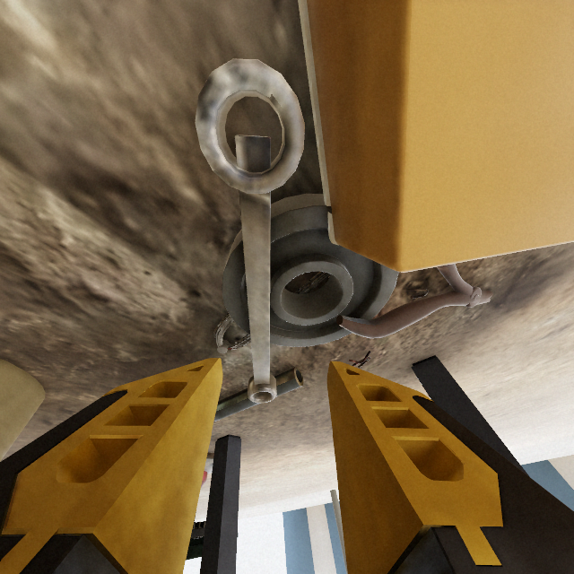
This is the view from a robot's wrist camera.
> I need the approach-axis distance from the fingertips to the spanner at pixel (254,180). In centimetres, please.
It's 2.3 centimetres.
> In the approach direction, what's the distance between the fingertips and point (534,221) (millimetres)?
About 10 millimetres, forward only.
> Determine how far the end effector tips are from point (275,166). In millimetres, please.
86 millimetres.
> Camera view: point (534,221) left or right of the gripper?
Right, I think.
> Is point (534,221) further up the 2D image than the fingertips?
Yep.
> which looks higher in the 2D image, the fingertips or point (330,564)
The fingertips are higher in the 2D image.
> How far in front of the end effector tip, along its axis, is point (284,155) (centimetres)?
Approx. 2.2 centimetres.
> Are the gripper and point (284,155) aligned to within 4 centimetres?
Nope
